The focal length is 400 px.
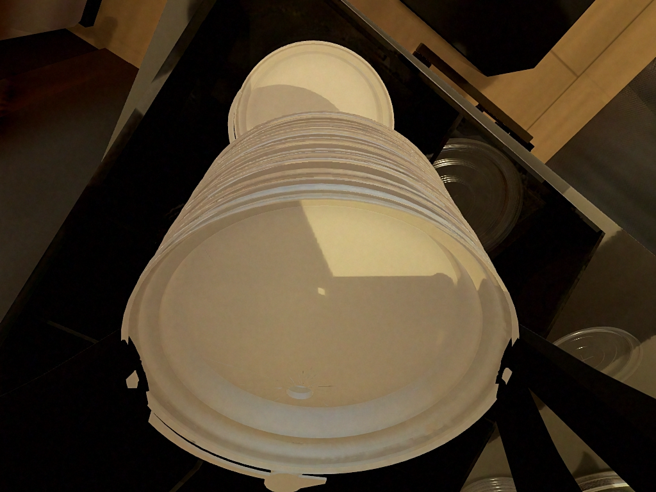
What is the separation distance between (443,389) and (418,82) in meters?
0.19

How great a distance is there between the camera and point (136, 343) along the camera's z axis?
0.10 m

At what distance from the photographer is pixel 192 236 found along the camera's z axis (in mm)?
85

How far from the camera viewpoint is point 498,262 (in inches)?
12.04

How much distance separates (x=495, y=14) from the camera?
0.72 metres

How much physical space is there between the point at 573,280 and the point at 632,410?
0.21m

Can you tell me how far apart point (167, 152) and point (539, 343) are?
8.54 inches

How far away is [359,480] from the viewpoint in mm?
249

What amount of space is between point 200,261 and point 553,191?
0.763ft

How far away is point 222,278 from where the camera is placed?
0.336ft

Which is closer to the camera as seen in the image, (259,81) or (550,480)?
(550,480)

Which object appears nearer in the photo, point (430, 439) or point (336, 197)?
point (336, 197)

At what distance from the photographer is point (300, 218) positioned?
9.3 cm

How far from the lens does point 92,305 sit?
0.20m

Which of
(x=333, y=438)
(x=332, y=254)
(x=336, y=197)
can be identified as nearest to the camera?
(x=336, y=197)

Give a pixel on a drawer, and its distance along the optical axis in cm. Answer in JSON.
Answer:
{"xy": [474, 93], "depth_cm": 32.6}

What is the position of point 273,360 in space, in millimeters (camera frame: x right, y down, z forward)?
(-16, 34, 119)

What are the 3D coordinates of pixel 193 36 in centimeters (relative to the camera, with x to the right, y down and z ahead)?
(-5.4, -8.4, 16.2)
